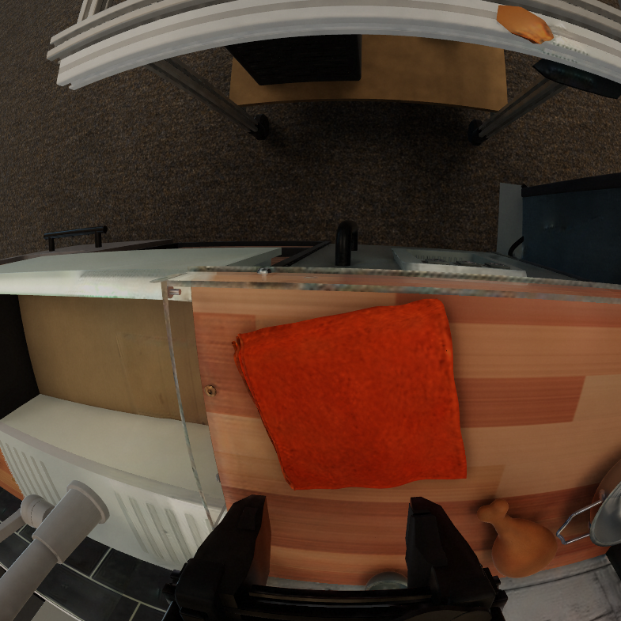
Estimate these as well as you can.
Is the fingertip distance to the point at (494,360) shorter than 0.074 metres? Nope
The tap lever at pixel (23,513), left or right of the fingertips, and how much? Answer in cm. Left by 28.8 centimetres
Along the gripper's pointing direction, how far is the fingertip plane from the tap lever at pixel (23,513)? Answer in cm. About 5.0 centimetres
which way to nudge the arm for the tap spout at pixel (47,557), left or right Left
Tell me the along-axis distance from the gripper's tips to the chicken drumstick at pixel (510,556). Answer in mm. About 54 millimetres
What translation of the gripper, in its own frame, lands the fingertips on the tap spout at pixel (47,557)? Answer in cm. Left by 23.3 centimetres, then down by 11.7 centimetres, then forward by 2.3 centimetres
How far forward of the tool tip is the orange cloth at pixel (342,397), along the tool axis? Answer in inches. About 2.3 inches
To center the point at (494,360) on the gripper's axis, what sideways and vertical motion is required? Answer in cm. Right by 7.8 centimetres, then up by 4.9 centimetres
